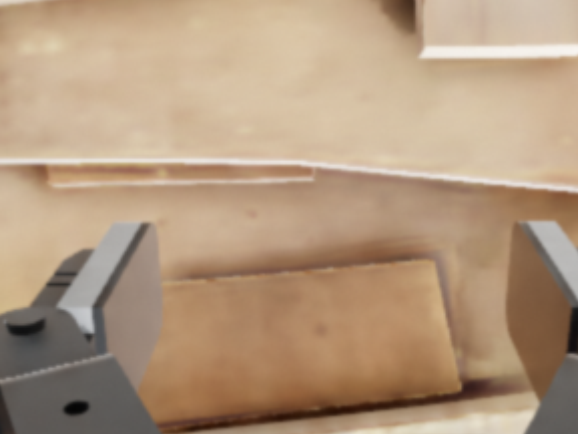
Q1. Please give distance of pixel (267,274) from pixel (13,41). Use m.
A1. 0.096 metres

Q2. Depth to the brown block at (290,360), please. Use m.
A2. 0.244 metres

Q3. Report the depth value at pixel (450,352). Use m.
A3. 0.242 metres

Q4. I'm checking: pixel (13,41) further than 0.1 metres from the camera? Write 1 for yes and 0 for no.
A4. 1

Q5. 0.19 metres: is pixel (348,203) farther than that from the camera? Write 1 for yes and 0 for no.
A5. 1

